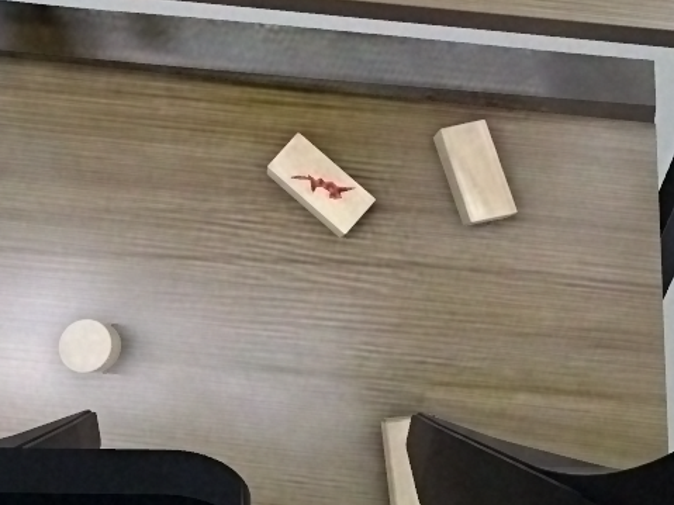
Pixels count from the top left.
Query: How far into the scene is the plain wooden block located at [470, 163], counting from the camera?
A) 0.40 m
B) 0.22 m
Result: A
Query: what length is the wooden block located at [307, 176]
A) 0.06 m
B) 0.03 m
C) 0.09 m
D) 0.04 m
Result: A
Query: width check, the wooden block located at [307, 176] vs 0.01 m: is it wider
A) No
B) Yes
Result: B
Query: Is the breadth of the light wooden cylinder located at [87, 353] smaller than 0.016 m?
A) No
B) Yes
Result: A
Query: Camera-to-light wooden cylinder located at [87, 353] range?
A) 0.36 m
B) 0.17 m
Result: A
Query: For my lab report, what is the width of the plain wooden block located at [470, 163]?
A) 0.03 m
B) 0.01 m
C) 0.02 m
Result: A
